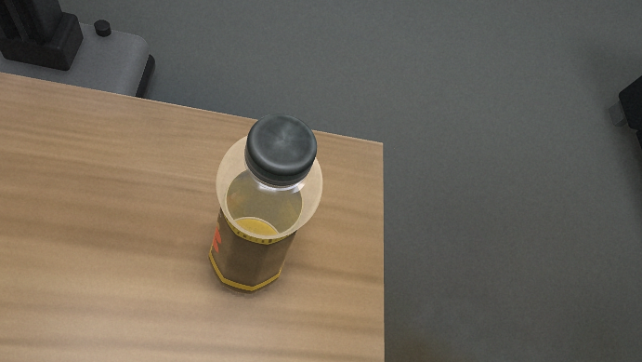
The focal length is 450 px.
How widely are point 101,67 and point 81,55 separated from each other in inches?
2.56

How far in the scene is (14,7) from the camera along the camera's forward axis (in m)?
0.999

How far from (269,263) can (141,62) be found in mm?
1088

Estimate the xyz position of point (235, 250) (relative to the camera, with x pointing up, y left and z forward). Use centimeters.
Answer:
(-5.4, 6.6, 34.5)

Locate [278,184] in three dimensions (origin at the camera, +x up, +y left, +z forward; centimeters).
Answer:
(-0.2, 2.6, 26.2)

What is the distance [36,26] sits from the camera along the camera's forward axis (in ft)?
3.411

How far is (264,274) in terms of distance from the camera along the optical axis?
1.278 ft

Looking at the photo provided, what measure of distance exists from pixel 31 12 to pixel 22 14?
37mm

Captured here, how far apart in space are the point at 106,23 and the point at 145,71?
0.530ft

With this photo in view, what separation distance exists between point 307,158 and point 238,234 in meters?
0.097

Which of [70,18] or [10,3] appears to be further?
[70,18]

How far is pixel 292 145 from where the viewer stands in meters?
0.258

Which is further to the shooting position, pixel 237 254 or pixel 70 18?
pixel 70 18

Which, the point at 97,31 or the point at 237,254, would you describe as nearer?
the point at 237,254

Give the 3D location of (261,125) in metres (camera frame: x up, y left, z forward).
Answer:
(0.032, 0.035, 0.259)

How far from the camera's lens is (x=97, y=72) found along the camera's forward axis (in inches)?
46.89

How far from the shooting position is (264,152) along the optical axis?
9.89 inches

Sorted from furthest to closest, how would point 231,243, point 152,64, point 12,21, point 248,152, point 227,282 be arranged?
point 152,64 > point 12,21 > point 227,282 > point 231,243 > point 248,152

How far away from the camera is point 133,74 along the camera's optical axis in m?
1.230

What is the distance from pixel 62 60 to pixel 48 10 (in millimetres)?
123

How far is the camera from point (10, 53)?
3.677 feet

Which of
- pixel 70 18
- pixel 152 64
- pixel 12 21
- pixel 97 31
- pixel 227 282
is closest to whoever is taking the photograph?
pixel 227 282

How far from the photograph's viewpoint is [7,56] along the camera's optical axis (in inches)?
44.51
